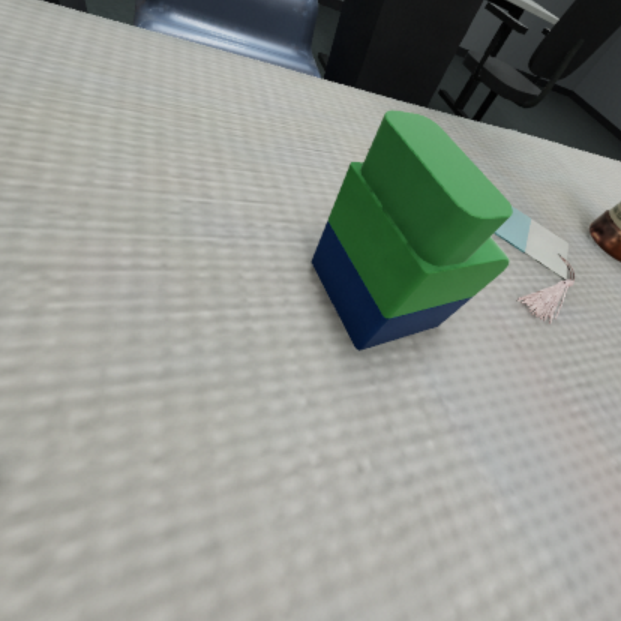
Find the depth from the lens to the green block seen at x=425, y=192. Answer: 10.5 centimeters
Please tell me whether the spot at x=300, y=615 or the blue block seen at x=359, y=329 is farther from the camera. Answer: The blue block seen at x=359, y=329
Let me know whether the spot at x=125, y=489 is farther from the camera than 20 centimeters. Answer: No
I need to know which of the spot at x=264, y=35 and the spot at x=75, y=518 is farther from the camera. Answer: The spot at x=264, y=35
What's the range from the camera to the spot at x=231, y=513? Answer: 10.7 centimeters
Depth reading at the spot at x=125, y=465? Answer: 10.7 centimeters
